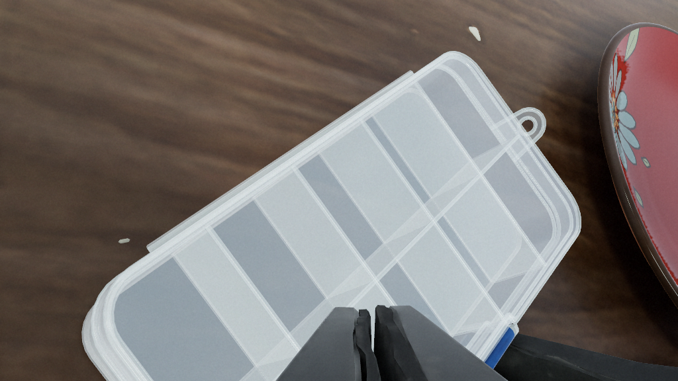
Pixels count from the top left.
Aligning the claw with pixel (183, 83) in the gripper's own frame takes 1.7 inches left and 0.9 inches up.
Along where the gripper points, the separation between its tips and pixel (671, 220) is 5.6 inches.
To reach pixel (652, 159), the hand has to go right.
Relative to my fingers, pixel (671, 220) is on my right.
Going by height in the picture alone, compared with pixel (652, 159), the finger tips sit lower.
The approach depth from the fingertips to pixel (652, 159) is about 6.3 inches.
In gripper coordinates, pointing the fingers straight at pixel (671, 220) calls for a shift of 5.0 inches right and 1.9 inches down.
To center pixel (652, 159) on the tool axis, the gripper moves 4.9 inches right and 1.2 inches down.
